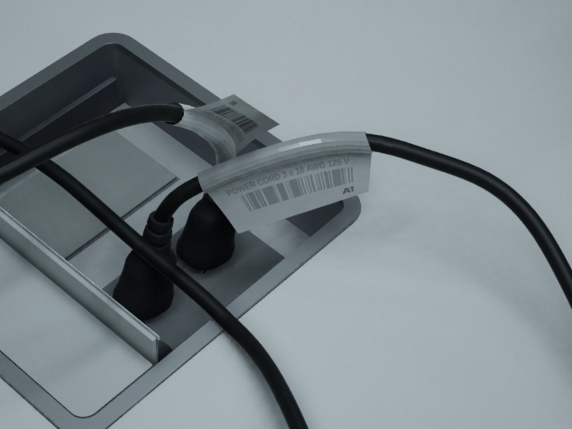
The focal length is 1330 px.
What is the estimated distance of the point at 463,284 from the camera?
524 millimetres

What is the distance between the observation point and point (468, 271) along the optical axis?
52.9 centimetres

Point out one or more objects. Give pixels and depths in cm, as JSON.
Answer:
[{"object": "table outlet lid", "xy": [144, 345], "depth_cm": 48.7}]

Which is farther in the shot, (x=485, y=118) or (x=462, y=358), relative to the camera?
(x=485, y=118)

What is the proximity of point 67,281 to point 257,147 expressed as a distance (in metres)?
0.111

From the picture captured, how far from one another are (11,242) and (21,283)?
0.019m

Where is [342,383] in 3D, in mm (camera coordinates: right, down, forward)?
(21, 62, 490)

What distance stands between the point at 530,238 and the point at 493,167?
4.0cm

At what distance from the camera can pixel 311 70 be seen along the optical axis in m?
0.600

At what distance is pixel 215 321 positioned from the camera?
0.504m

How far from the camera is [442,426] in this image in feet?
1.576

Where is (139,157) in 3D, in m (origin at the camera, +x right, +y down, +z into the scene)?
(-0.066, -0.026, 0.603)

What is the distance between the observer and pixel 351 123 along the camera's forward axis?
22.80 inches

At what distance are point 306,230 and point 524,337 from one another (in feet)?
0.381

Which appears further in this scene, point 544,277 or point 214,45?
point 214,45

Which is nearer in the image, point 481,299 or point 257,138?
point 481,299

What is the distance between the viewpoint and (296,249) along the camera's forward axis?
52.9 cm

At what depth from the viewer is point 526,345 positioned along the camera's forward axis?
50.6 cm
